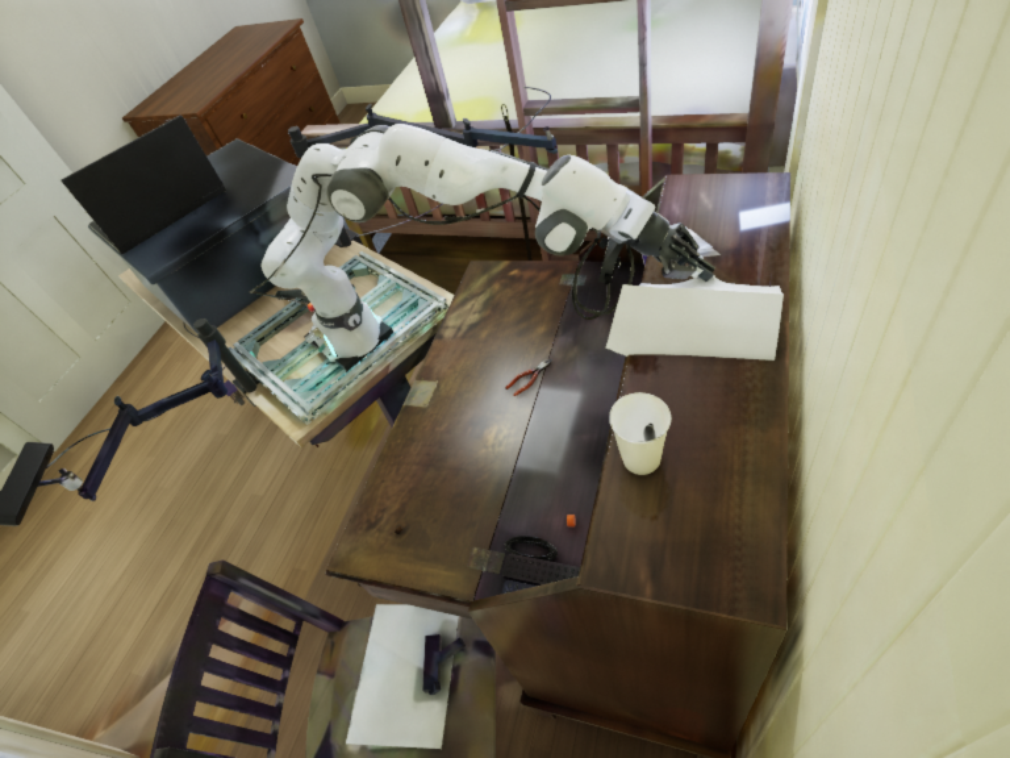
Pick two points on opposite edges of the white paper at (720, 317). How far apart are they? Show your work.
Actual size: about 27.7 cm
Opposite edges: (614, 314), (779, 319)
Size in pixels = sqrt((779 - 614)^2 + (319 - 314)^2) = 165 px
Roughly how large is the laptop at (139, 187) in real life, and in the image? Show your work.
Actual size: about 35.8 cm
Opposite edges: (91, 217), (202, 150)
Size in pixels = sqrt((202 - 91)^2 + (217 - 150)^2) = 130 px
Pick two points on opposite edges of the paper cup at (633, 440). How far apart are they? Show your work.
Actual size: about 12.2 cm
Opposite edges: (627, 468), (646, 393)
Size in pixels = sqrt((646 - 627)^2 + (468 - 393)^2) = 77 px
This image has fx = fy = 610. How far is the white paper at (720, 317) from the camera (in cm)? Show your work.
Depth = focal length * actual size / size in pixels = 610 * 27.7 / 165 = 102.4 cm
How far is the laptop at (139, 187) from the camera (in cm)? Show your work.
Depth = focal length * actual size / size in pixels = 610 * 35.8 / 130 = 168.0 cm
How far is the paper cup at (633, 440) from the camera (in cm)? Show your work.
Depth = focal length * actual size / size in pixels = 610 * 12.2 / 77 = 96.6 cm
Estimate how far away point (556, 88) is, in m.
2.327
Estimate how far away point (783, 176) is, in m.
1.344
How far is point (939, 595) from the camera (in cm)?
36.1
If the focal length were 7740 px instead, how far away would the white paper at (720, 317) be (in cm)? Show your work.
Depth = focal length * actual size / size in pixels = 7740 * 27.7 / 165 = 1299.4 cm
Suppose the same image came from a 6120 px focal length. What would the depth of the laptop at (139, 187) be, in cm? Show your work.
Depth = focal length * actual size / size in pixels = 6120 * 35.8 / 130 = 1685.4 cm
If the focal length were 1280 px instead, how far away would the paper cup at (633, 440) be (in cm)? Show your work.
Depth = focal length * actual size / size in pixels = 1280 * 12.2 / 77 = 202.8 cm
